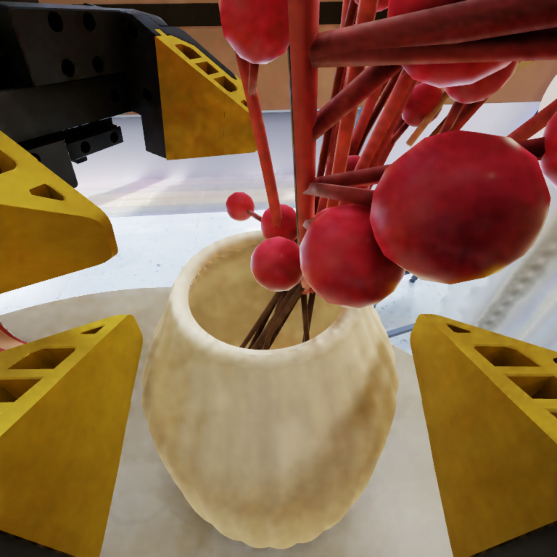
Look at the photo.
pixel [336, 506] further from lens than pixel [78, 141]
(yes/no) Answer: No
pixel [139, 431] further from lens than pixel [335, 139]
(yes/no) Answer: Yes
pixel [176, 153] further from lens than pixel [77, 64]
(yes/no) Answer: Yes
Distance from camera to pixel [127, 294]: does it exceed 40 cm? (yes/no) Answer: No
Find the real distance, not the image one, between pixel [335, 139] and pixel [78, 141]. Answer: Approximately 13.7 cm
